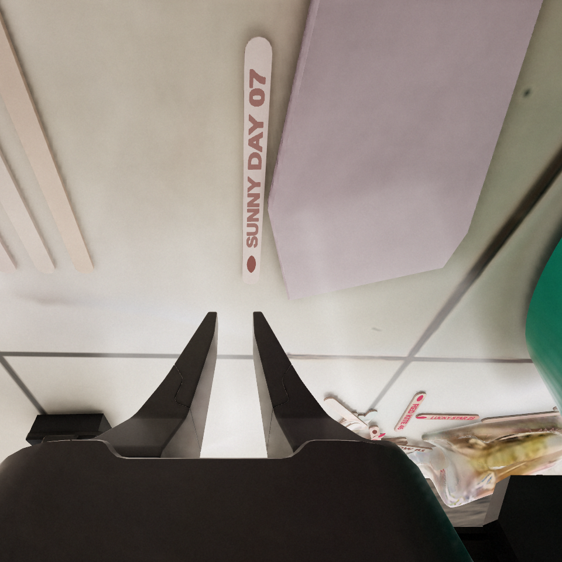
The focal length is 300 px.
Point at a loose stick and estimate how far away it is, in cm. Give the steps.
Position in the image: (252, 173)
Endpoints: (254, 283), (258, 36)
Apparent span = sqrt((258 - 254)^2 + (283 - 36)^2) = 247 px
Actual span ≈ 11.0 cm
Distance = focal length * actual span / apparent span = 300 * 11.0 / 247 = 13.4 cm
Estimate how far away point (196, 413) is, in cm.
10.6
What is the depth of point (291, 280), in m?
0.165
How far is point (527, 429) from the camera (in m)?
0.306
